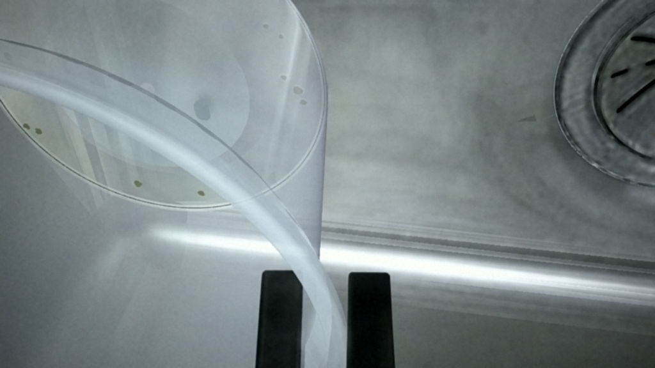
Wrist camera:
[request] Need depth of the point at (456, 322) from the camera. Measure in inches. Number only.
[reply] 13.5
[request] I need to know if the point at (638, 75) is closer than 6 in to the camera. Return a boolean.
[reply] false
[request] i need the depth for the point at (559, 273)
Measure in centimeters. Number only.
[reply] 34.8
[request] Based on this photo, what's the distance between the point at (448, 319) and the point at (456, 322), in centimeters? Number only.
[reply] 0.4
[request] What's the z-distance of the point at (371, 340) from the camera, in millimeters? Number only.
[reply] 115
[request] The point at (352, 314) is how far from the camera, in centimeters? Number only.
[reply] 11.9
